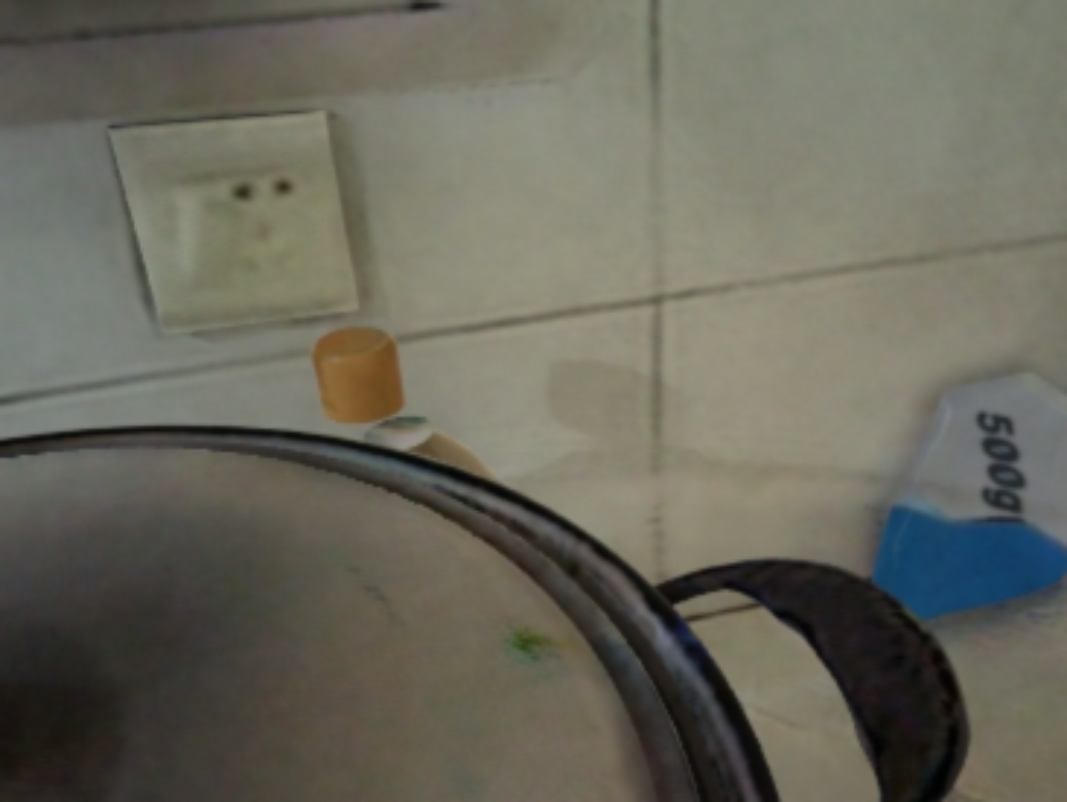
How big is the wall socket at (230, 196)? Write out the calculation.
Physical size ≈ 8.8 cm
Opposite edges: (216, 116), (253, 323)
Size in pixels = √((253 − 216)² + (323 − 116)²) = 210 px
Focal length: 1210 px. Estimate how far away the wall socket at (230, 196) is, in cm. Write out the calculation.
Depth = focal length × physical size / size in pixels = 1210 × 8.8 / 210 = 50.7 cm
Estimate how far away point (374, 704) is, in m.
0.250
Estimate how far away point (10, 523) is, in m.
0.305
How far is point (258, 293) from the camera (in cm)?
52.0
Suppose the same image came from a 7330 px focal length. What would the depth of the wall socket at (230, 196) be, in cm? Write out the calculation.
Depth = focal length × physical size / size in pixels = 7330 × 8.8 / 210 = 307.2 cm
